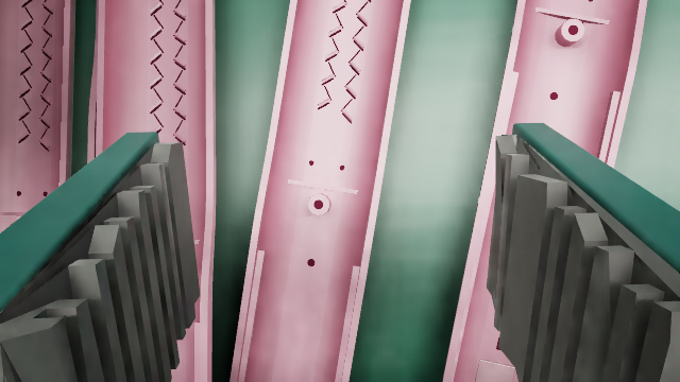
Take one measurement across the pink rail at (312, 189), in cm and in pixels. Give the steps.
Physical span ≈ 2.9 cm
Edge pixels: (260, 181), (379, 200)
Span in the image = √((379 − 260)² + (200 − 181)²) = 121 px
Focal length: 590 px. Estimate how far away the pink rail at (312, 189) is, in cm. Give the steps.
Depth = focal length × physical span ÷ span in the image = 590 × 2.9 ÷ 121 = 14.1 cm
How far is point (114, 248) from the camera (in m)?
0.05
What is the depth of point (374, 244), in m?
0.15
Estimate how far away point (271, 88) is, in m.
0.15
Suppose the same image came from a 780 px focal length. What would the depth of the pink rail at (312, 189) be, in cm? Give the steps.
Depth = focal length × physical span ÷ span in the image = 780 × 2.9 ÷ 121 = 18.7 cm
